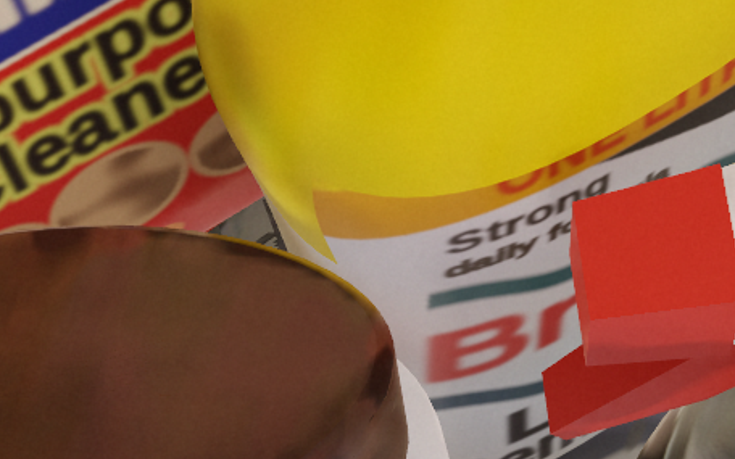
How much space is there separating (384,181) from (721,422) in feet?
0.227

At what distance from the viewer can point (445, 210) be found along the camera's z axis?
21.4cm

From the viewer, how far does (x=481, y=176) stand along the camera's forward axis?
8.23 inches

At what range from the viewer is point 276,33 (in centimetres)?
20.2

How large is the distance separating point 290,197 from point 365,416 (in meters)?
0.056

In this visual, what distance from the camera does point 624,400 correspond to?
21.0 centimetres

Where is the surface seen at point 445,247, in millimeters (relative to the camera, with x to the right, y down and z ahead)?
(9, 2, 223)

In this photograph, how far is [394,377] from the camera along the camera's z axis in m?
0.176

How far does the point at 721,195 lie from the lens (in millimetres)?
182

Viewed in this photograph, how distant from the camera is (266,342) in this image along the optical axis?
0.563 ft

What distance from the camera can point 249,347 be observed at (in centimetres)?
17.1

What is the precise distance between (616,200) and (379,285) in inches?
2.32

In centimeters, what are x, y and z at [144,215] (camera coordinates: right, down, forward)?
(-3.5, -0.2, 29.4)

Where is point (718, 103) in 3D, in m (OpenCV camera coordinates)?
(0.043, -0.015, 0.223)

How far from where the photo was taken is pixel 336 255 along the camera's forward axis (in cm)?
23.3

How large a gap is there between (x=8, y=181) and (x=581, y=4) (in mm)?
110
